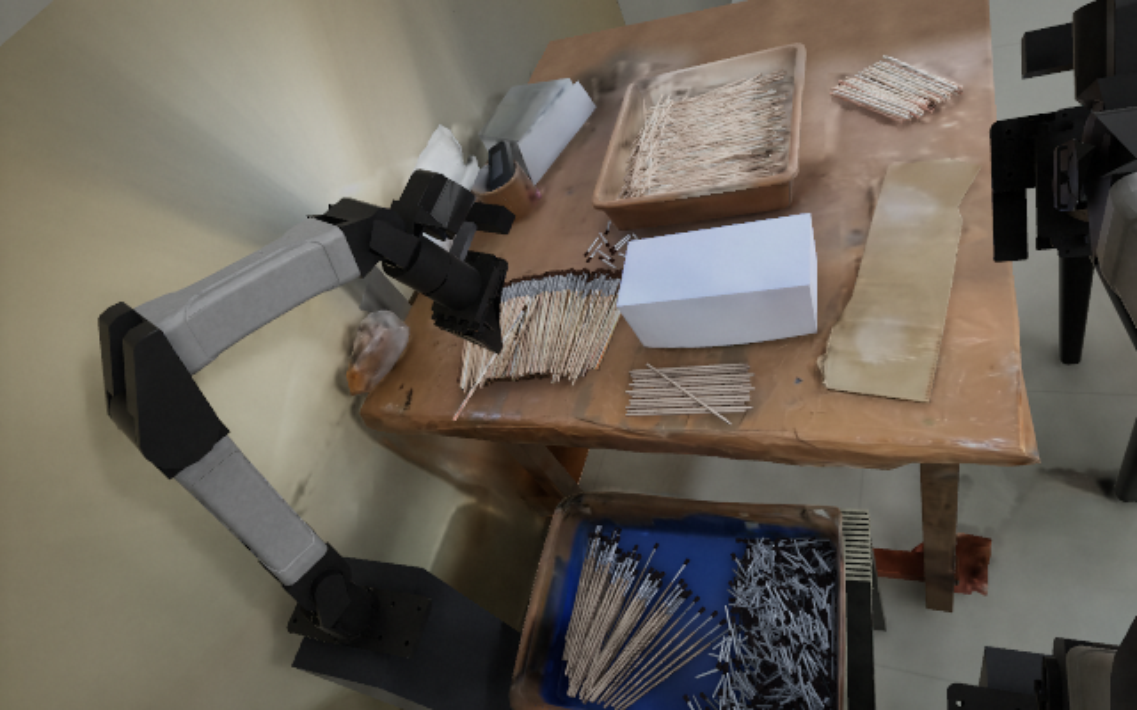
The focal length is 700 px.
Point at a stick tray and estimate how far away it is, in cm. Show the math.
Pixel: (683, 162)
Edges: (605, 151), (801, 124)
Span in pixels = √((801 - 605)² + (151 - 124)²) = 198 px
Physical span ≈ 29.8 cm
Distance = focal length × physical span / span in pixels = 700 × 29.8 / 198 = 105.4 cm
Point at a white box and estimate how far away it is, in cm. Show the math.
Pixel: (686, 306)
Edges: (616, 303), (817, 272)
Span in pixels = √((817 - 616)² + (303 - 272)²) = 203 px
Physical span ≈ 23.5 cm
Distance = focal length × physical span / span in pixels = 700 × 23.5 / 203 = 81.0 cm
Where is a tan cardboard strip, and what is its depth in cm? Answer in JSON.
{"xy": [898, 343], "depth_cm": 78.4}
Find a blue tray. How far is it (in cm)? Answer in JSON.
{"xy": [567, 540], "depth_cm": 105.1}
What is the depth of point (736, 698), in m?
0.878
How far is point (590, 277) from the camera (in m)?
1.023
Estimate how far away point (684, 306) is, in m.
0.834
